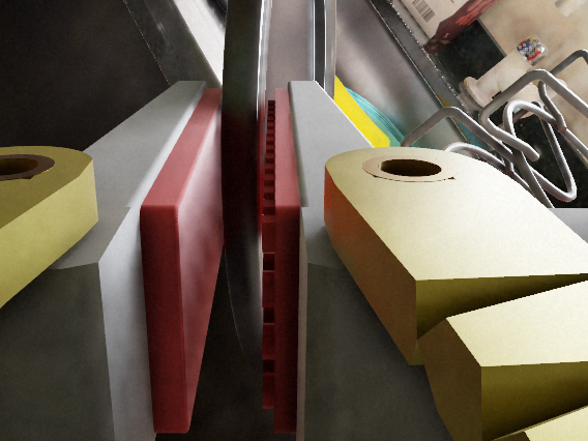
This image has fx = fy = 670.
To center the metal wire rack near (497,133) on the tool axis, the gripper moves 11 cm to the right and 5 cm down.
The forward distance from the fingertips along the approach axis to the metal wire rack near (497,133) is 21 cm.
